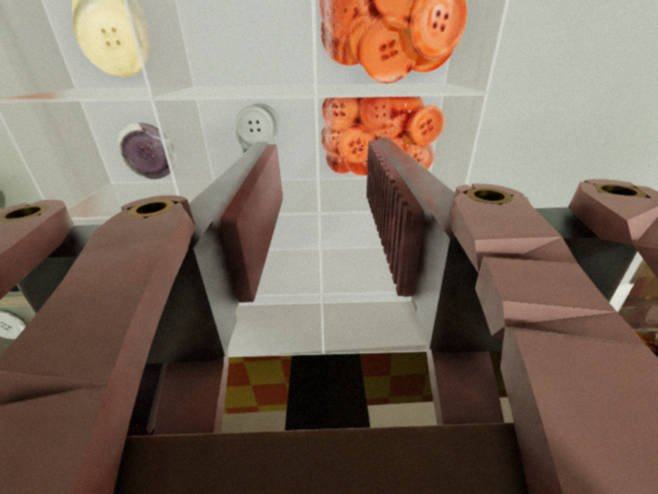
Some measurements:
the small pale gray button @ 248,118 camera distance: 147 mm
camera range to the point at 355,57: 139 mm
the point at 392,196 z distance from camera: 67 mm
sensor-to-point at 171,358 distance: 54 mm
